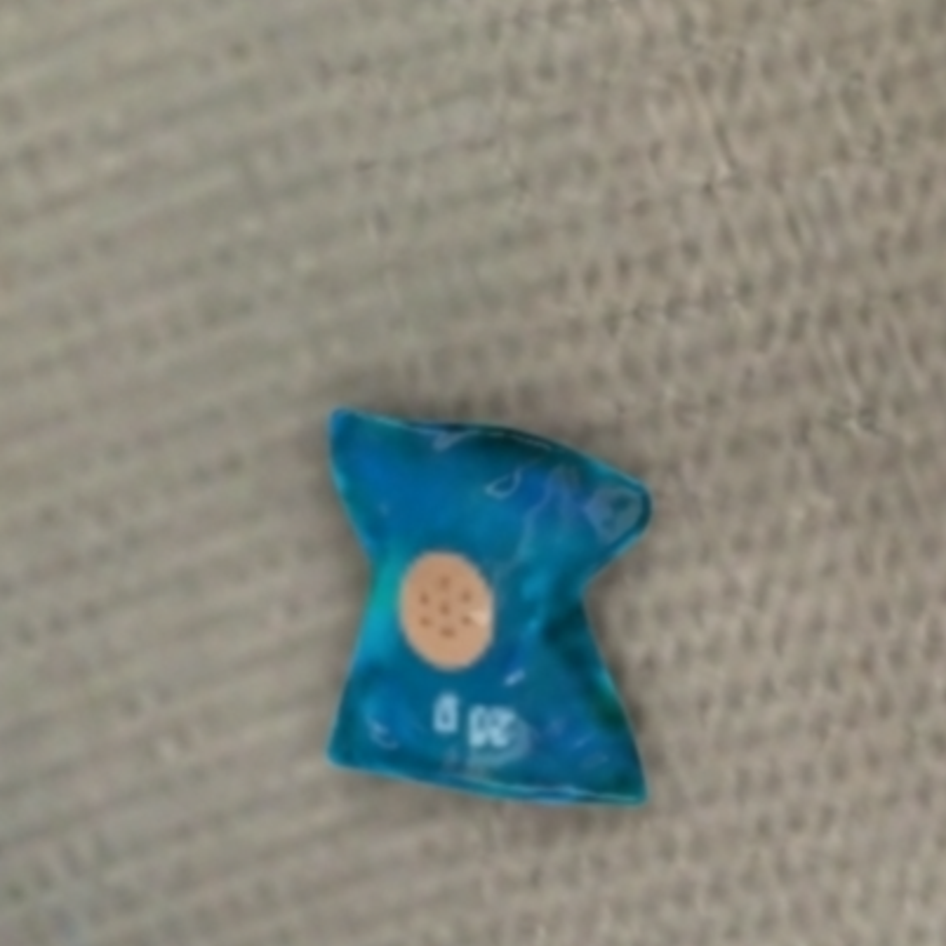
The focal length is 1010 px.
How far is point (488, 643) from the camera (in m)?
0.209
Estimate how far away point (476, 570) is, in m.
0.209
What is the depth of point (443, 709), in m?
0.215
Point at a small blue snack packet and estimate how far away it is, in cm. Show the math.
Location: (457, 674)
Edges: (485, 795), (491, 424)
Span in the image = sqrt((491 - 485)^2 + (795 - 424)^2) = 371 px
Actual span ≈ 8.1 cm
Distance = focal length * actual span / span in the image = 1010 * 8.1 / 371 = 22.1 cm
